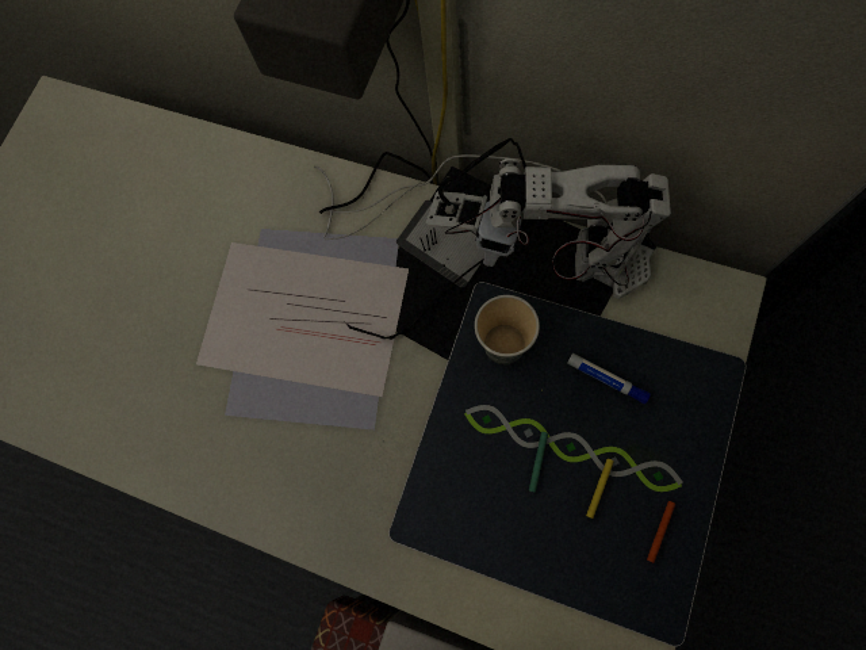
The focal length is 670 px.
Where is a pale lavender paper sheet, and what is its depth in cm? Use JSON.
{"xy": [260, 401], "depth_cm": 94.9}
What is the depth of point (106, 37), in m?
1.128
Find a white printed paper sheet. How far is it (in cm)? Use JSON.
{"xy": [307, 313], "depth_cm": 98.2}
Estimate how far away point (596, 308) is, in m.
0.955
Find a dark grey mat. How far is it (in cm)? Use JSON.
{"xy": [475, 497], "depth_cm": 89.0}
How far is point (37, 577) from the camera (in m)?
1.625
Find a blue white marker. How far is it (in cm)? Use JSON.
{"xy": [578, 363], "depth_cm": 91.5}
